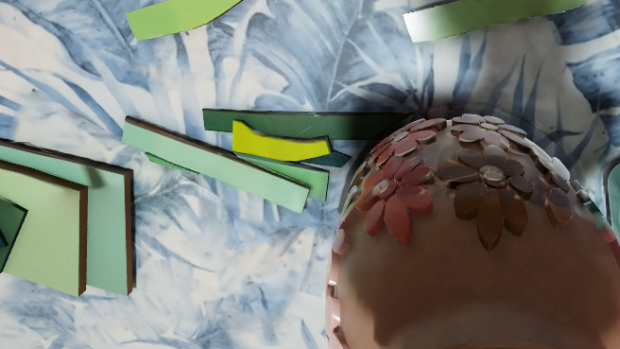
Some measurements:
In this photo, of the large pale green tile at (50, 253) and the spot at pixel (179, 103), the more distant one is the large pale green tile at (50, 253).
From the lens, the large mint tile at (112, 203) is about 0.378 m away.
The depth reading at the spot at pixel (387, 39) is 0.282 m.
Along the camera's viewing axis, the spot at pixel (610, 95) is 0.256 m out.
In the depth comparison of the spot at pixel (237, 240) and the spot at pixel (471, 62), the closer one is the spot at pixel (471, 62).
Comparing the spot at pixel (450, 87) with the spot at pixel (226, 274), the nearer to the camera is the spot at pixel (450, 87).
